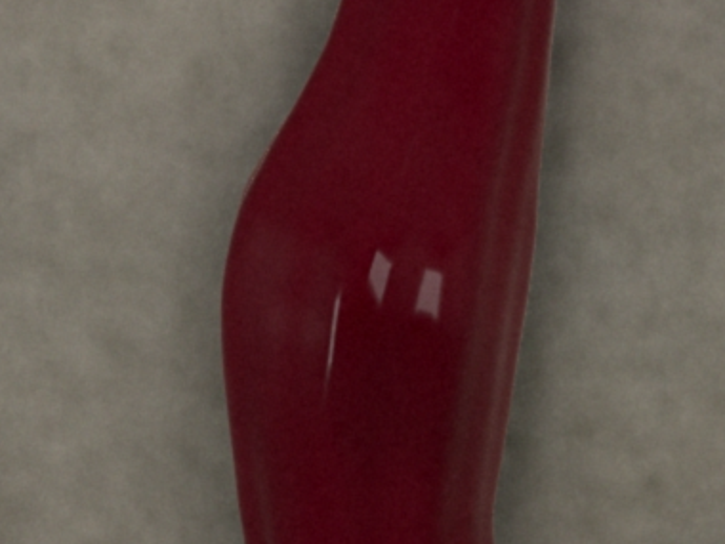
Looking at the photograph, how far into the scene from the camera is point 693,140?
0.709 ft

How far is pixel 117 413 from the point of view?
0.771 ft

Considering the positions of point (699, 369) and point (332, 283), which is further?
point (699, 369)

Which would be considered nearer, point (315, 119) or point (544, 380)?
point (315, 119)

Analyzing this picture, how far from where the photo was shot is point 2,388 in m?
0.236

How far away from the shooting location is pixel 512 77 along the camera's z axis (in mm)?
192

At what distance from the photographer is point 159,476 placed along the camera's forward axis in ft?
0.777

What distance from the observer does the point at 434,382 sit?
19.1 centimetres

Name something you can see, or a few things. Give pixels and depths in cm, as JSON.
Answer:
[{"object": "red pepper", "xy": [359, 319], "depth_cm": 18.4}]

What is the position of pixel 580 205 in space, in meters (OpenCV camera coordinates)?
(0.033, -0.010, 0.220)

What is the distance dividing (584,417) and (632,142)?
4.4 centimetres

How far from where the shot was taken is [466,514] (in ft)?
0.678

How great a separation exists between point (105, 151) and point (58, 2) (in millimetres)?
24

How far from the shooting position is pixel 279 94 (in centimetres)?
22.0

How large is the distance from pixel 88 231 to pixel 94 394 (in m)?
0.027

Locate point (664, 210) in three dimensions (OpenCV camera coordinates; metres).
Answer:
(0.046, -0.009, 0.219)

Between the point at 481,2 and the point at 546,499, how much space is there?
84 millimetres
